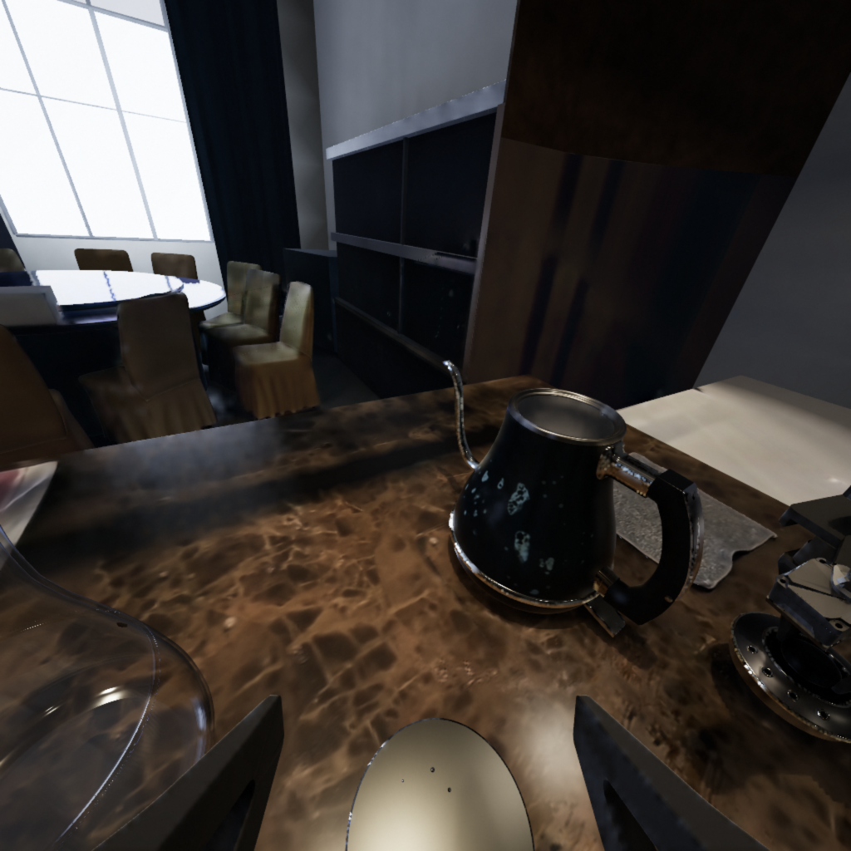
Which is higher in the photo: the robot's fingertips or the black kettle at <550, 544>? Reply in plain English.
The black kettle at <550, 544> is higher in the photo.
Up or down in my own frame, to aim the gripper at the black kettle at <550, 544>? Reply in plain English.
In the gripper's own frame, pointing straight at the black kettle at <550, 544> requires the gripper to move down.
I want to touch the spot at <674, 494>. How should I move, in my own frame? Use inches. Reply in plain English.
6.1 inches to the right, 0.4 inches up and 5.2 inches forward to reach the spot at <674, 494>.
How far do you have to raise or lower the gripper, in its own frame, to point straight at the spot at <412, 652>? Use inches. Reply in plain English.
The gripper's vertical error to the spot at <412, 652>, expressed in its own frame, is 5.3 inches down.
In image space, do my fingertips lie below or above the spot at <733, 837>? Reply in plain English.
The fingertips appear above the spot at <733, 837> in the 2D image.
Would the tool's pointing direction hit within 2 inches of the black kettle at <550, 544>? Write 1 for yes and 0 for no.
0
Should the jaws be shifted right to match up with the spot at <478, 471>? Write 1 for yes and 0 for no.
1
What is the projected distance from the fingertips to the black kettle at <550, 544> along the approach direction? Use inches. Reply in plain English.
6.9 inches from the fingertips.
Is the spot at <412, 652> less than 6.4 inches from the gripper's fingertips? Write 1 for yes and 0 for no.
0
